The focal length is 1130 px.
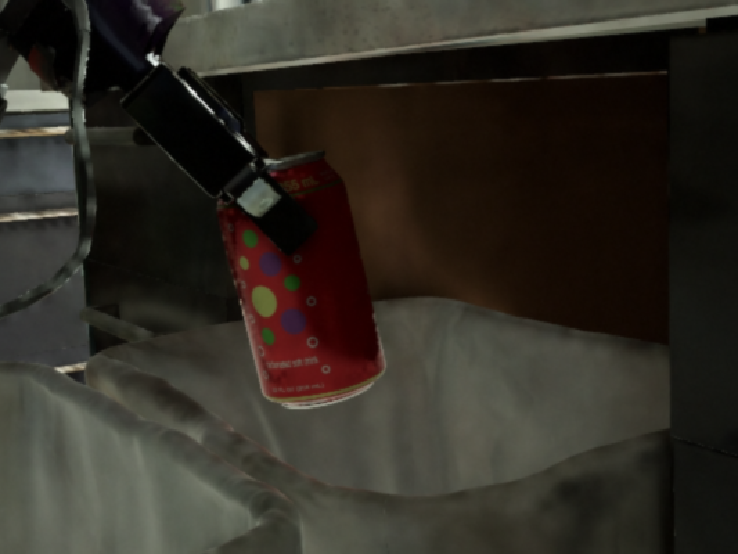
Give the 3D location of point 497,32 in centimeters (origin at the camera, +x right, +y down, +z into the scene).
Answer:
(5.4, -10.2, 47.2)

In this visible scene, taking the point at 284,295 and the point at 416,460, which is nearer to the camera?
the point at 284,295

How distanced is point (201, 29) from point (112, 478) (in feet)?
1.01

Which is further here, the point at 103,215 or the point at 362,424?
the point at 103,215

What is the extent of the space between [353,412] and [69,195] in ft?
5.12

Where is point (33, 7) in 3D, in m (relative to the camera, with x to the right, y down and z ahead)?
(-0.152, -0.123, 0.518)

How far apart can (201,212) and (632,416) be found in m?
0.34

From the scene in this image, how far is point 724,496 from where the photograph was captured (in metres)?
0.42

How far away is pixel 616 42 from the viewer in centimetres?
46.4

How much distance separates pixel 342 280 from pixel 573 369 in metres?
0.21

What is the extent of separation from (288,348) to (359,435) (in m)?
0.22

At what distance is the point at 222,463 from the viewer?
47.1 cm

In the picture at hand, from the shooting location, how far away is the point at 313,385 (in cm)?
55.9

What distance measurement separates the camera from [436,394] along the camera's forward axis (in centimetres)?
79.9

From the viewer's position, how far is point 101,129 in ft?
2.91

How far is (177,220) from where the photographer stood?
0.86 m

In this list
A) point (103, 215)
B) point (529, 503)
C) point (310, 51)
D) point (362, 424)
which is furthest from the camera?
point (103, 215)

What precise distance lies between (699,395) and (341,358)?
0.20m

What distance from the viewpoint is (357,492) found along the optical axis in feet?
1.41

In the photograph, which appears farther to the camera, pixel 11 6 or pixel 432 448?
pixel 432 448

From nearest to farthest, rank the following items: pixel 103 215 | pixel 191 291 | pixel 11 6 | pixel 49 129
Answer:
1. pixel 11 6
2. pixel 191 291
3. pixel 103 215
4. pixel 49 129

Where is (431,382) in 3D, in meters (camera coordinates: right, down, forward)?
(0.044, 0.075, 0.804)

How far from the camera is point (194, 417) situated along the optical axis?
0.57m
